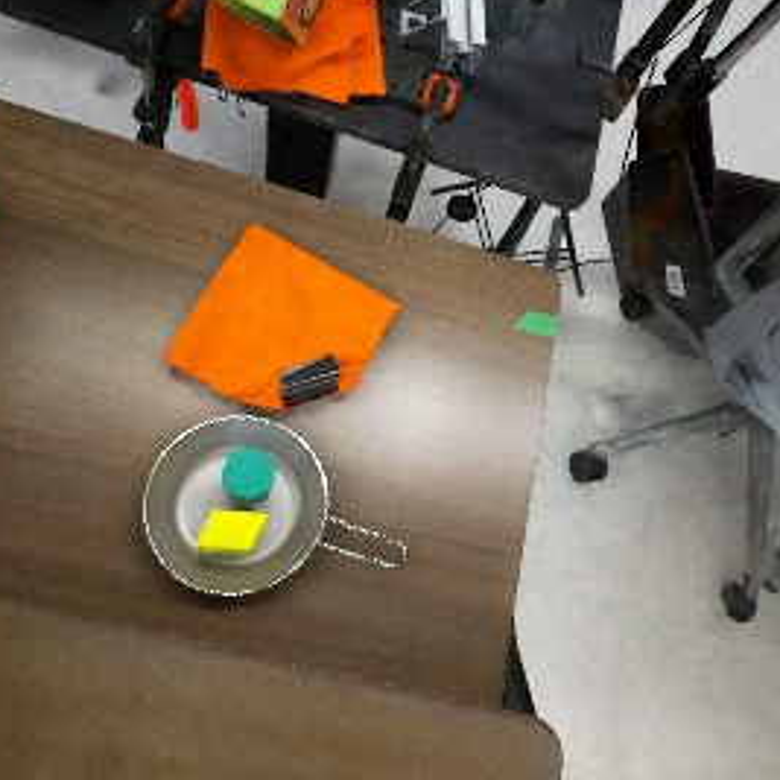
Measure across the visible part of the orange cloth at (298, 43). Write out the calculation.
Real size ≈ 17.4 cm
Edges: (201, 53), (379, 35)
Size in the image = √((379 - 201)² + (53 - 35)²) = 179 px
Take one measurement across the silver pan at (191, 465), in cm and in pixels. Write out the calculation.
Real size ≈ 12.8 cm
Edges: (252, 417), (282, 581)
Size in the image = √((282 - 252)² + (581 - 417)²) = 167 px
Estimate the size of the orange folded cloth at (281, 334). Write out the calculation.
Real size ≈ 14.9 cm
Edges: (205, 291), (358, 379)
Size in the image = √((358 - 205)² + (379 - 291)²) = 177 px
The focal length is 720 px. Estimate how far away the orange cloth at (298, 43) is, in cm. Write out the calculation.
Distance from the camera = focal length · real size / size in the image = 720 · 17.4 / 179 = 70.0 cm
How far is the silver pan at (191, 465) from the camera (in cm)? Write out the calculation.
Distance from the camera = focal length · real size / size in the image = 720 · 12.8 / 167 = 55.2 cm
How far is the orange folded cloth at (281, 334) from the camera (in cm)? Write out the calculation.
Distance from the camera = focal length · real size / size in the image = 720 · 14.9 / 177 = 60.6 cm
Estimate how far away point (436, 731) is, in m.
0.424
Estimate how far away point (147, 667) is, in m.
0.401
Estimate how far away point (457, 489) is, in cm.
61.3
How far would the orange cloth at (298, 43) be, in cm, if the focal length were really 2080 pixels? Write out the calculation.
Distance from the camera = focal length · real size / size in the image = 2080 · 17.4 / 179 = 202.2 cm
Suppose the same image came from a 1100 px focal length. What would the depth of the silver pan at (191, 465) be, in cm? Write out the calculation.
Distance from the camera = focal length · real size / size in the image = 1100 · 12.8 / 167 = 84.3 cm
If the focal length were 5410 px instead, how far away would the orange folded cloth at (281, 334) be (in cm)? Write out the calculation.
Distance from the camera = focal length · real size / size in the image = 5410 · 14.9 / 177 = 455.4 cm
